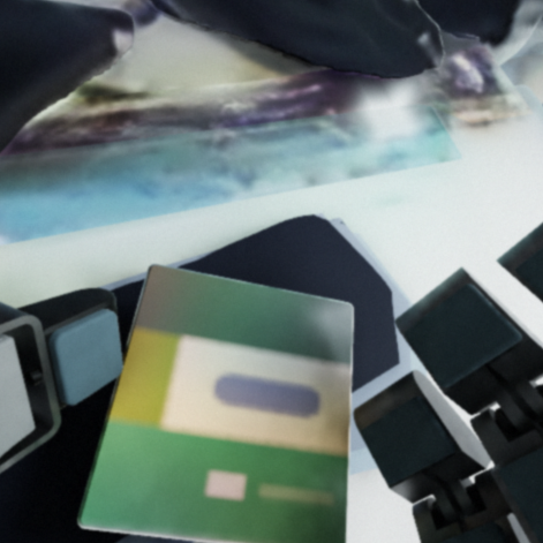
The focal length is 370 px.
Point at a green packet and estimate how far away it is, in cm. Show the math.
Location: (255, 427)
Opposite edges: (112, 395), (350, 422)
Span in pixels = sqrt((350 - 112)^2 + (422 - 395)^2) = 240 px
Physical span: about 7.6 cm
Distance from the camera = focal length * physical span / span in pixels = 370 * 7.6 / 240 = 11.7 cm
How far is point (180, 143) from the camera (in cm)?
21.1
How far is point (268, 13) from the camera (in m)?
0.249
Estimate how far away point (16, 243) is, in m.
0.172
